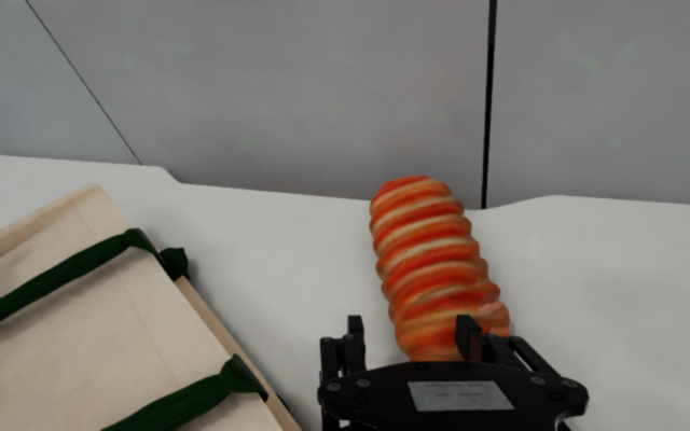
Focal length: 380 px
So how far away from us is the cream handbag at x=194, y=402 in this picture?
approx. 158mm

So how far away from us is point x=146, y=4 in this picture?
approx. 309mm

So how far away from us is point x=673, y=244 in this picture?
approx. 243mm

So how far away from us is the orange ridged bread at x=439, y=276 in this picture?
approx. 222mm

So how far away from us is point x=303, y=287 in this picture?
approx. 281mm

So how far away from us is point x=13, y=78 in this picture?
approx. 445mm

